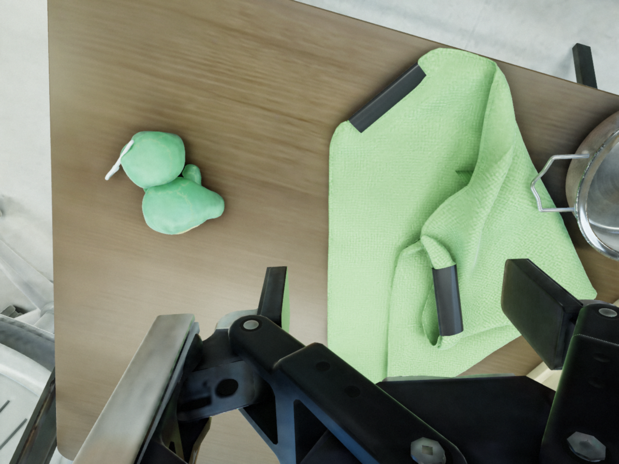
How far back from the lens is the green plush toy located at (155, 149)? Reply in plain English. Answer: From the lens, the green plush toy located at (155, 149) is about 9.7 inches away.
For the surface at (308, 257) and the surface at (184, 443), which is farther from the camera? Reply in plain English. Answer: Of the pair the surface at (308, 257) and the surface at (184, 443), the one farther out is the surface at (308, 257).
From the camera, how far is the surface at (262, 256)? Reply in plain English. Answer: The distance from the camera to the surface at (262, 256) is 12.1 inches.
How far away does the surface at (584, 340) sit from the point where this was shot? Reply in plain English. Answer: The camera is separated from the surface at (584, 340) by 3.7 inches.
How far does the surface at (335, 207) lie from the point of view of this shot? Reply in plain English. Answer: The z-distance from the camera to the surface at (335, 207) is 11.3 inches.
What's the 3D distance the surface at (262, 256) to the green plush toy located at (155, 149)? Reply in plain English. Answer: The vector from the surface at (262, 256) to the green plush toy located at (155, 149) has a length of 4.1 inches.
